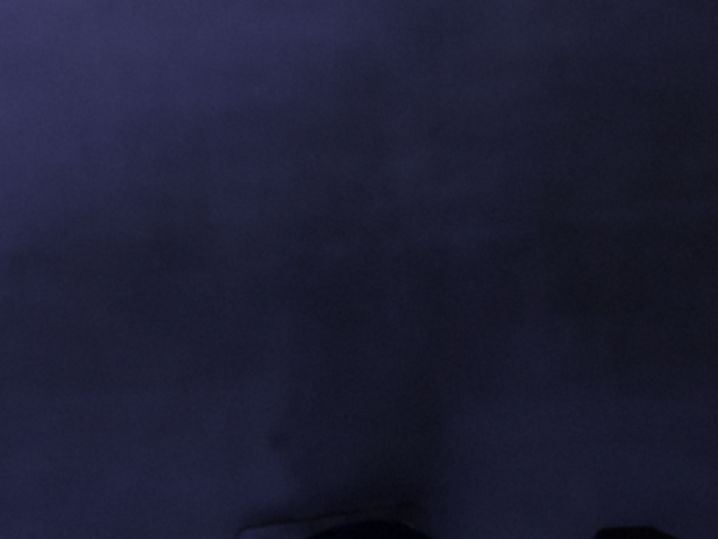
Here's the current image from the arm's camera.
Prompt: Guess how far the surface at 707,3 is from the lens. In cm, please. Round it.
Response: 15 cm

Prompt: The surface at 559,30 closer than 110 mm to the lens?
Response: no

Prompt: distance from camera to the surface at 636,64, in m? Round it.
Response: 0.15 m

